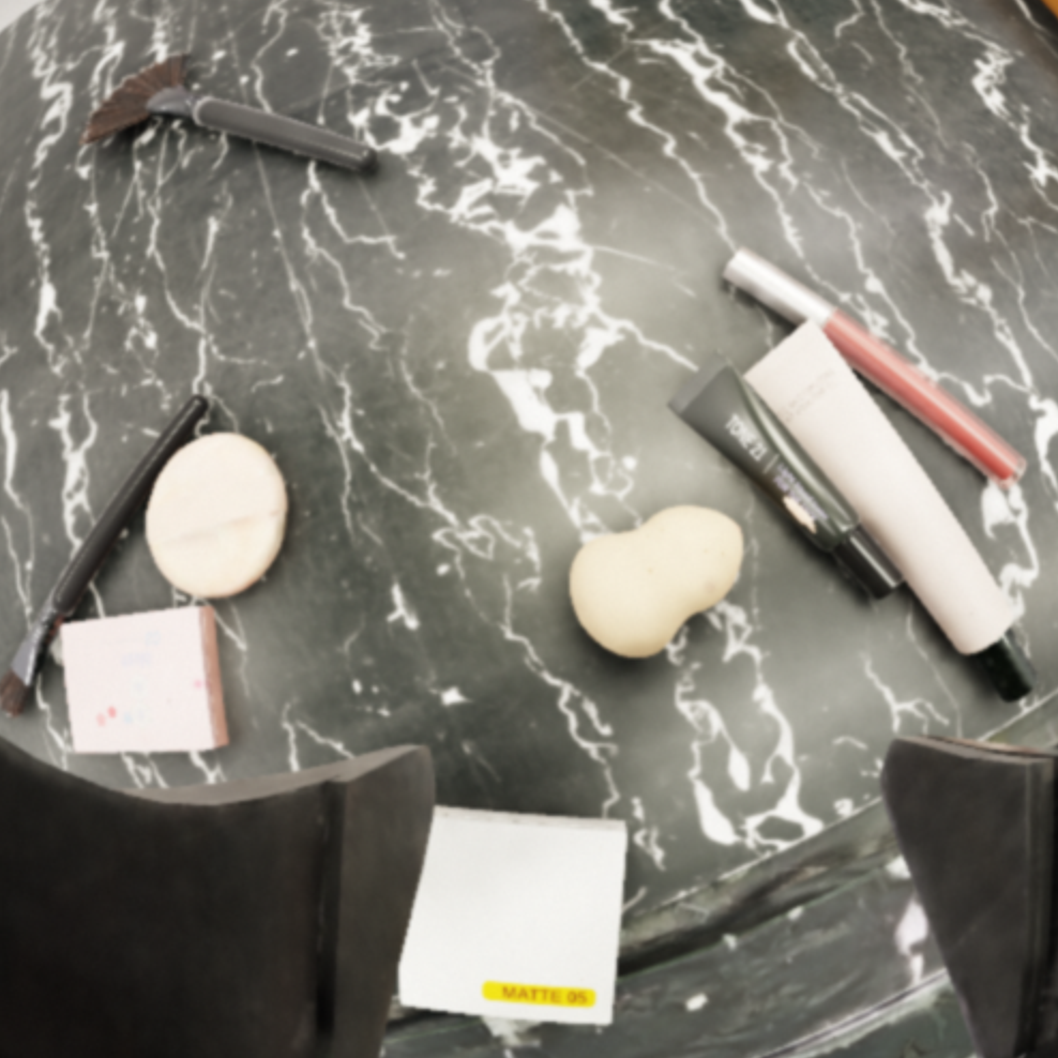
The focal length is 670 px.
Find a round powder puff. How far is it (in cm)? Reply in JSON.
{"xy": [234, 527], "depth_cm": 21.2}
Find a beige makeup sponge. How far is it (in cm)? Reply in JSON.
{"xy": [660, 568], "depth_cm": 18.9}
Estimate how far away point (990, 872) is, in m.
0.083
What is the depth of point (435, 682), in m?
0.222
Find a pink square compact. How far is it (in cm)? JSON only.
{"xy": [159, 684], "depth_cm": 20.9}
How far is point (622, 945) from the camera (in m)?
0.232
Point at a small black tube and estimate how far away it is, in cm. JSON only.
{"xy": [784, 467], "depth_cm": 20.8}
